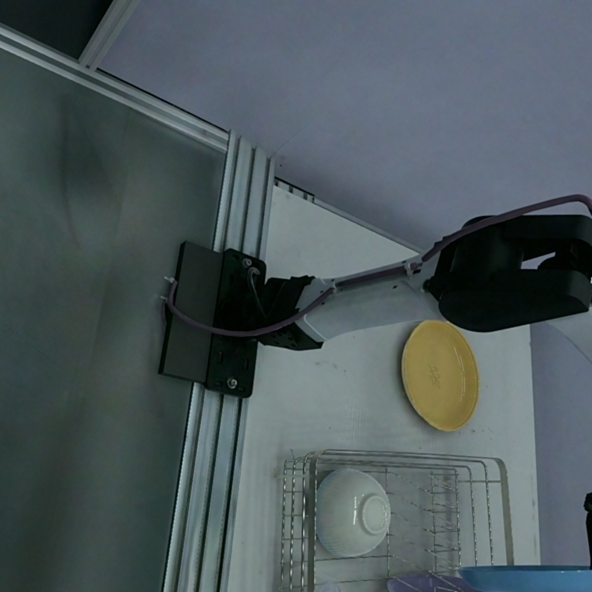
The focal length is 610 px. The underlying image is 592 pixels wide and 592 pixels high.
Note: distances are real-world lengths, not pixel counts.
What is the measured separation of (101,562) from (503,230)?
549 mm

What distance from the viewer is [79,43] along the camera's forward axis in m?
1.852

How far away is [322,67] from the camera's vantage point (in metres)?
0.789

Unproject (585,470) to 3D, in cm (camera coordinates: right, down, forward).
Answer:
(55.5, 33.6, 116.6)

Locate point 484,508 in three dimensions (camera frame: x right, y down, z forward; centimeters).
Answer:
(33.6, 38.0, 108.5)

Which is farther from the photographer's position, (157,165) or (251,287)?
(157,165)

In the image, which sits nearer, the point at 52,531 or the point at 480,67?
the point at 52,531

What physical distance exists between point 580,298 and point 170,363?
0.478 meters

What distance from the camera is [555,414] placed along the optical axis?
4.081 feet

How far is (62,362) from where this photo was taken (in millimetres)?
692

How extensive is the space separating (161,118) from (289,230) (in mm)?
253

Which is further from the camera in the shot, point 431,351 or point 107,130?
point 431,351

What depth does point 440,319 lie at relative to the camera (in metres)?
0.594

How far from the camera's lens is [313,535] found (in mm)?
722

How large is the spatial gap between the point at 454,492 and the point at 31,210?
77.4cm

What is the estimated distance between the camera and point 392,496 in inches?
37.80

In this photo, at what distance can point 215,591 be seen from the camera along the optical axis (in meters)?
0.754

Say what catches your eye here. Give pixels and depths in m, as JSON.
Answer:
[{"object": "metal wire dish rack", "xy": [509, 552], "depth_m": 0.940}, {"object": "yellow plate", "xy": [433, 346], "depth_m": 1.093}]
